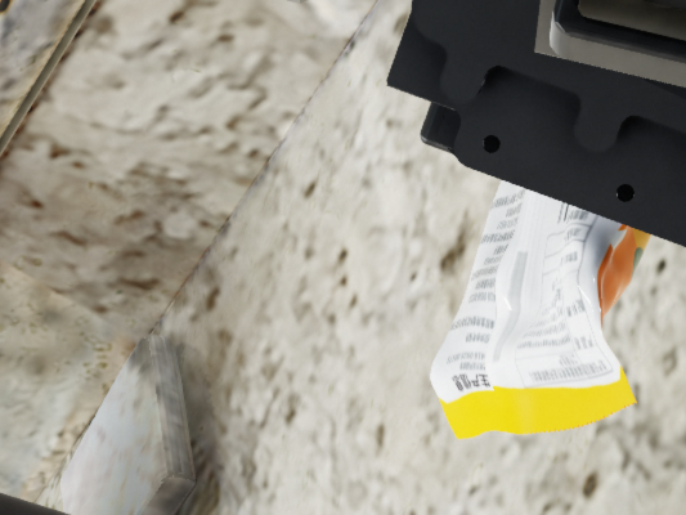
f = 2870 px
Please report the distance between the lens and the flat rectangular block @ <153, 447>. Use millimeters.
895

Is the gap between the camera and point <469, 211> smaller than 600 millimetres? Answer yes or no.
No.

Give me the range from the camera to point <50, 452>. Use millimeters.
987

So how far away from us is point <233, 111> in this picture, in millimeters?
904

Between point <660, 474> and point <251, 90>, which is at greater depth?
point <251, 90>

